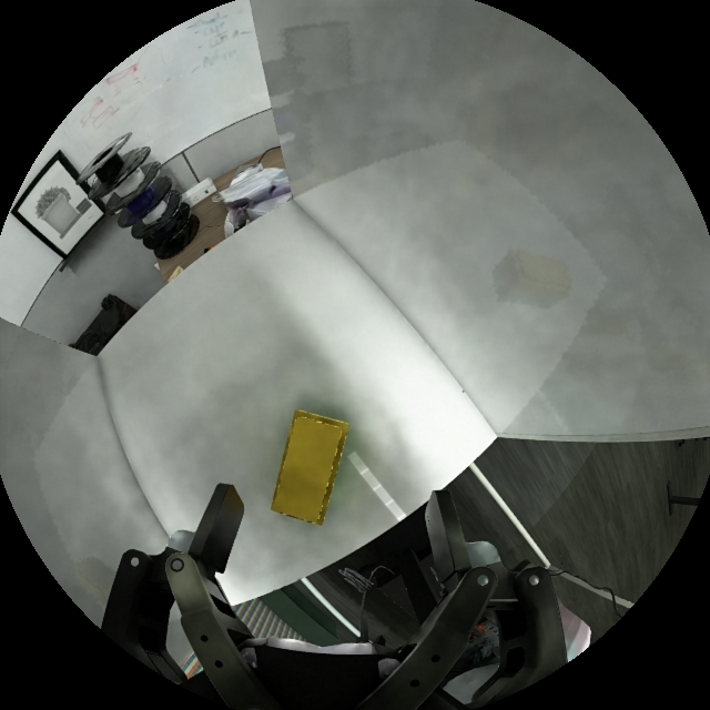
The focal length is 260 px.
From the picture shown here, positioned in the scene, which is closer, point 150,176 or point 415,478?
point 415,478

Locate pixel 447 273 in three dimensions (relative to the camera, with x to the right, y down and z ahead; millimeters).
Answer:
(46, -41, 118)

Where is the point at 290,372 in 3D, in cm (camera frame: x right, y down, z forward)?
(-4.8, 1.3, 18.7)

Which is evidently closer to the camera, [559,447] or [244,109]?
[244,109]

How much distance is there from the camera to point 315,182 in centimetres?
16.7

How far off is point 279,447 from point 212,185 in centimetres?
96.8

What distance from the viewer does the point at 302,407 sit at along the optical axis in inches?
7.12

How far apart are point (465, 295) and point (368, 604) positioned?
1681 millimetres

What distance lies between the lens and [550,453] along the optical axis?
1.19 m

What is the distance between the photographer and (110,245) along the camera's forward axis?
619 mm

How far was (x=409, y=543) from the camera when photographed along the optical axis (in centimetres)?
95.8

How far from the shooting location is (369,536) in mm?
157

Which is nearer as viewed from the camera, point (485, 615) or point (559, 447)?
point (485, 615)

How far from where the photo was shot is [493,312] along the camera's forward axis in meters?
0.11

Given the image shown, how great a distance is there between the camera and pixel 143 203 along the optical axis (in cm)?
45.7

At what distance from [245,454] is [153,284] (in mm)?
1251

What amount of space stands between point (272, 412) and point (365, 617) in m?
0.68
